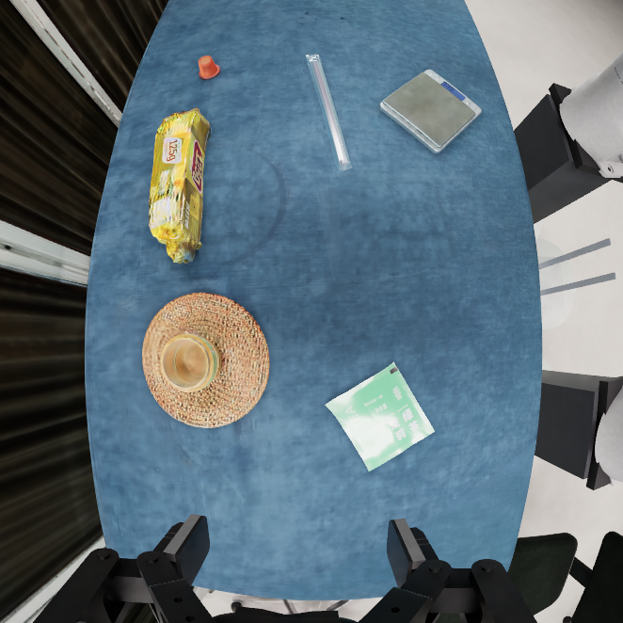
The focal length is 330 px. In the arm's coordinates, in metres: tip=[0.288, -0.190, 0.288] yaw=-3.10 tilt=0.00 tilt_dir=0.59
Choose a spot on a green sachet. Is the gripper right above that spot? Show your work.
Green sachet: at (385, 412)
Going straight down, the gripper lands at: (308, 422)
Gap right in the picture ≈ 0.085 m
Gap up in the picture ≈ 0.010 m
Picture right, in the arm's axes = (cos(yaw), sin(yaw)) = (cos(-3.10), sin(-3.10)) = (-0.999, -0.042)
Picture up, in the arm's axes = (-sin(yaw), cos(yaw)) = (0.042, -0.999)
Move = gap right × picture right + gap up × picture up = 0.085 × (-0.999, -0.042) + 0.010 × (0.042, -0.999) = (-0.084, -0.014) m
Goal = tip + move = (0.288, -0.190) + (-0.084, -0.014) = (0.204, -0.204) m
Distance to move = √((-0.084)² + (-0.014)²) = 0.085 m
Lined up (within 0.02 m)? 0.085 ≥ 0.02, so no
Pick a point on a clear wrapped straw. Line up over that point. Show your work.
Clear wrapped straw: at (333, 138)
Going straight down, the gripper lands at: (308, 422)
Gap right in the picture ≈ 0.030 m
Gap up in the picture ≈ 0.336 m
Picture right, in the arm's axes = (cos(yaw), sin(yaw)) = (cos(-3.10), sin(-3.10)) = (-0.999, -0.042)
Picture up, in the arm's axes = (-sin(yaw), cos(yaw)) = (0.042, -0.999)
Move = gap right × picture right + gap up × picture up = 0.030 × (-0.999, -0.042) + 0.336 × (0.042, -0.999) = (-0.016, -0.337) m
Goal = tip + move = (0.288, -0.190) + (-0.016, -0.337) = (0.272, -0.527) m
Distance to move = √((-0.016)² + (-0.337)²) = 0.337 m
Already lined up (within 0.02 m)? 0.337 ≥ 0.02, so no
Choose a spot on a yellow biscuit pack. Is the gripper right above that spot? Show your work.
Yellow biscuit pack: at (183, 198)
Going straight down, the gripper lands at: (308, 422)
Gap right in the picture ≈ -0.136 m
Gap up in the picture ≈ 0.243 m
Picture right, in the arm's axes = (cos(yaw), sin(yaw)) = (cos(-3.10), sin(-3.10)) = (-0.999, -0.042)
Picture up, in the arm's axes = (-sin(yaw), cos(yaw)) = (0.042, -0.999)
Move = gap right × picture right + gap up × picture up = -0.136 × (-0.999, -0.042) + 0.243 × (0.042, -0.999) = (0.146, -0.237) m
Goal = tip + move = (0.288, -0.190) + (0.146, -0.237) = (0.434, -0.427) m
Distance to move = √(0.146² + (-0.237)²) = 0.278 m
Lined up (within 0.02 m)? 0.278 ≥ 0.02, so no
